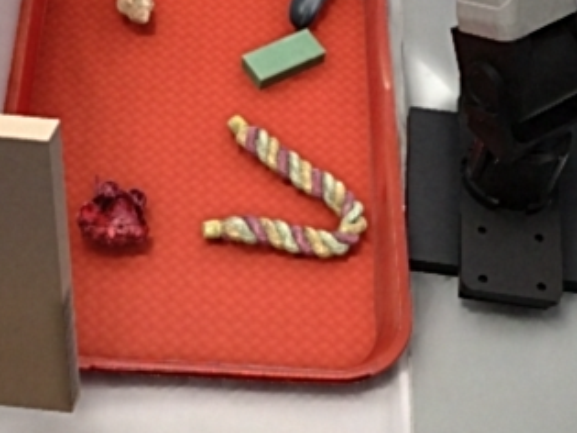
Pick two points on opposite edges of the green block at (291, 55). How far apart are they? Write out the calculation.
True size ≈ 6.4 cm
Endpoints: (247, 74), (319, 44)
Size in pixels = √((319 - 247)² + (74 - 44)²) = 78 px
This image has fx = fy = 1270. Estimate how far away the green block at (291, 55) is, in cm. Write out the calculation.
Depth = focal length × true size / size in pixels = 1270 × 6.4 / 78 = 104.2 cm
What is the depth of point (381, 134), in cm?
96.7
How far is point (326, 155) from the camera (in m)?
0.97
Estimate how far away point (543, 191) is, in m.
0.89
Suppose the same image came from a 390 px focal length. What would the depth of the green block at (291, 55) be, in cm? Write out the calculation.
Depth = focal length × true size / size in pixels = 390 × 6.4 / 78 = 32.0 cm
